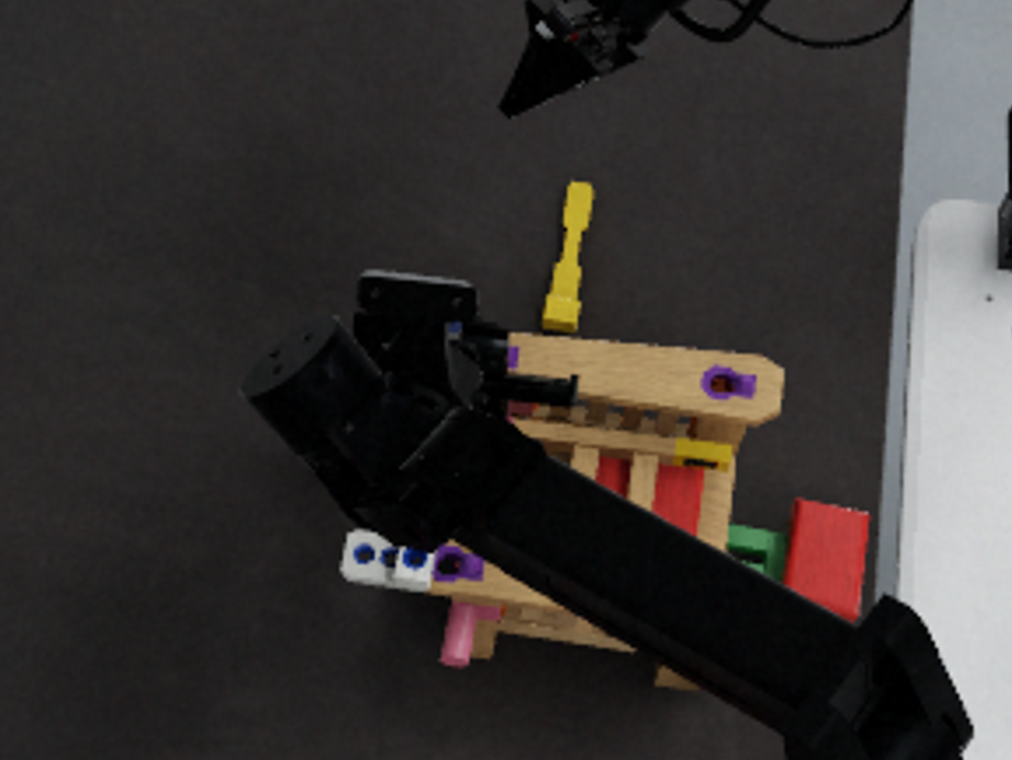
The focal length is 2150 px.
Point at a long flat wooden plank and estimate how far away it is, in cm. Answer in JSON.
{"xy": [618, 380], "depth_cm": 134.9}
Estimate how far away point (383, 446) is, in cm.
109.8
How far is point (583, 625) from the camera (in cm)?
135.1
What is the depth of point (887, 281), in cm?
156.8
